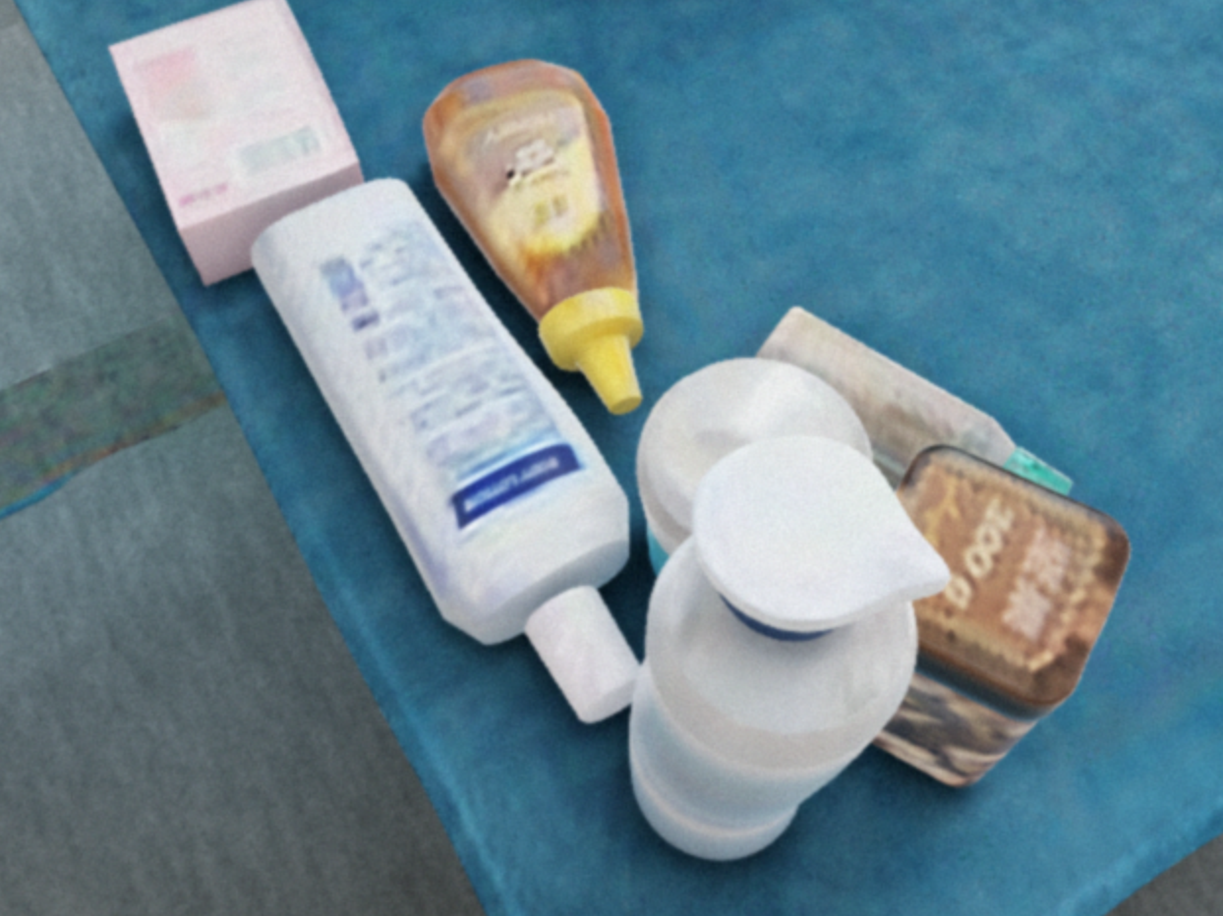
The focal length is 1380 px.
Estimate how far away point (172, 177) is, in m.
0.50
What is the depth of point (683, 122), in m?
0.57
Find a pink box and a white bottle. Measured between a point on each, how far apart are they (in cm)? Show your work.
Pink box: pixel (223, 146), depth: about 51.2 cm
White bottle: pixel (435, 447), depth: about 44.6 cm
Difference in the image plane: about 13.9 cm
Depth difference = 51.2 - 44.6 = 6.6 cm
Total distance = sqrt(difference in the image plane^2 + depth difference^2) = sqrt(13.9^2 + 6.6^2) = 15.4 cm
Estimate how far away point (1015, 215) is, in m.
0.56
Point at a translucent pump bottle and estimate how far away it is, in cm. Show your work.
Location: (724, 742)
Edge pixels: (651, 598), (898, 706)
Apparent span = sqrt((898 - 651)^2 + (706 - 598)^2) = 270 px
Actual span: about 5.9 cm
Distance = focal length * actual span / apparent span = 1380 * 5.9 / 270 = 30.2 cm
